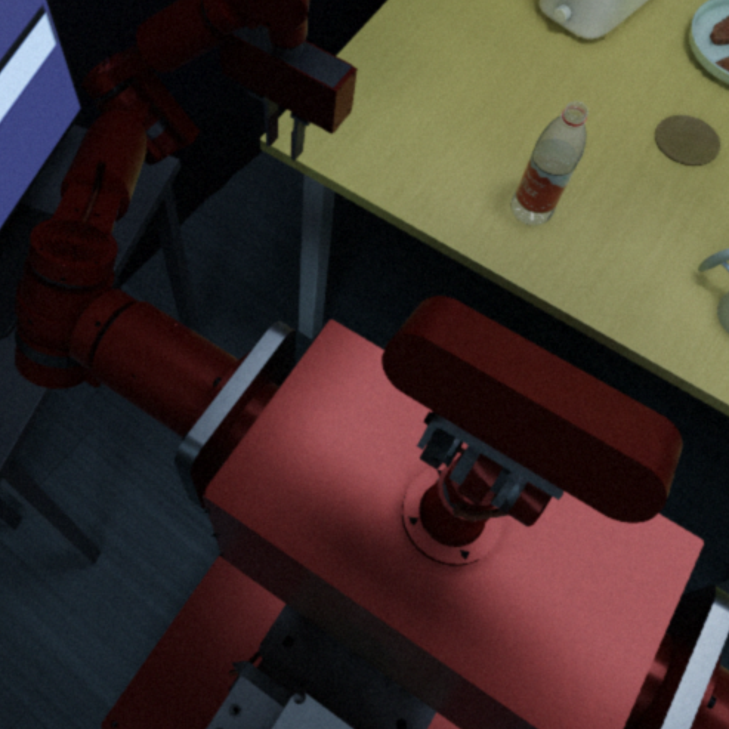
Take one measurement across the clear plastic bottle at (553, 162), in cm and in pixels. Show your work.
Actual span ≈ 6.0 cm
Opposite edges: (532, 152), (572, 172)
Span in the image = √((572 - 532)² + (172 - 152)²) = 45 px
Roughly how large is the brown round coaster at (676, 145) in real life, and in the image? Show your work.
Actual span ≈ 10.2 cm
Opposite edges: (655, 140), (719, 140)
Span in the image = 719 - 655 = 64 px
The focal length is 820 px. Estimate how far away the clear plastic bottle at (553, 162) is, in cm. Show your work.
Distance from the camera = focal length × actual span / span in the image = 820 × 6.0 / 45 = 109.3 cm
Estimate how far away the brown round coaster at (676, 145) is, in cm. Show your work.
Distance from the camera = focal length × actual span / span in the image = 820 × 10.2 / 64 = 130.7 cm
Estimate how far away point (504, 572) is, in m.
0.551
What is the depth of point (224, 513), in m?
0.583
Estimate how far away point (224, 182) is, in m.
2.173
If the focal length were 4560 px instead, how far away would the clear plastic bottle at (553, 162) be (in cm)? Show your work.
Distance from the camera = focal length × actual span / span in the image = 4560 × 6.0 / 45 = 608.0 cm
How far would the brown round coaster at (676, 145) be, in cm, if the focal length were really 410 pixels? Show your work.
Distance from the camera = focal length × actual span / span in the image = 410 × 10.2 / 64 = 65.3 cm
